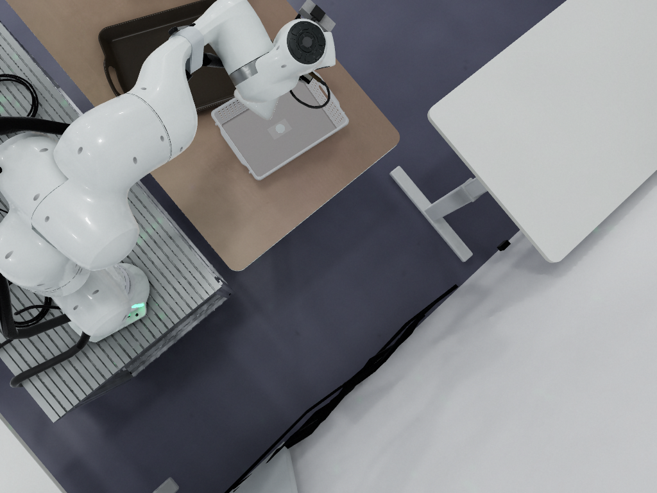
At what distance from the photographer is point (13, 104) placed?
1313mm

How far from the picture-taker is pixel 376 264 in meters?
2.150

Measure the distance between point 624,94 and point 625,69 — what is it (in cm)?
8.8

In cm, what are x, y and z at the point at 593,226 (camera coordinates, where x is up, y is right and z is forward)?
(5.9, 79.4, 141.0)

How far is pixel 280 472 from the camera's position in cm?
166.3

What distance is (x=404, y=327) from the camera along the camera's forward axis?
2.116 metres

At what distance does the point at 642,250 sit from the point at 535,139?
1.444 ft

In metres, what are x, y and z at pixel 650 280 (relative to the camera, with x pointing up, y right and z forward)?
(-0.075, 0.712, 1.042)

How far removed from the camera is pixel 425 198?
7.181 feet

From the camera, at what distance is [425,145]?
89.18 inches

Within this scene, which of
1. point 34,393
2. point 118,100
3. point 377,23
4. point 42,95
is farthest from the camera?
point 377,23

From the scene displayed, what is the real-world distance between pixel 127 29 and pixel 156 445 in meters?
1.550

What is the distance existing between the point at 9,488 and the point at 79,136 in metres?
1.056

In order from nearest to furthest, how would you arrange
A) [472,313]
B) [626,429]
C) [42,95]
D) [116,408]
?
[626,429], [42,95], [472,313], [116,408]

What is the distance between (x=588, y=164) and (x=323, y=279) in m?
1.130

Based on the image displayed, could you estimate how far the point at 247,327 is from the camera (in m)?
2.034

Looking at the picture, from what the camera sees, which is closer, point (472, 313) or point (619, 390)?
point (619, 390)

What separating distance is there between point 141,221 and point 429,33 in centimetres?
176.5

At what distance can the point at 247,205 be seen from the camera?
1.232 meters

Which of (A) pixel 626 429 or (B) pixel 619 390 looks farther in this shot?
(B) pixel 619 390

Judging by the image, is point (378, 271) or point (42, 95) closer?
point (42, 95)

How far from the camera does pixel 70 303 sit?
2.931 ft

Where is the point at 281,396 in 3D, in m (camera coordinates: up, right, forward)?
(-0.641, -0.202, 2.014)
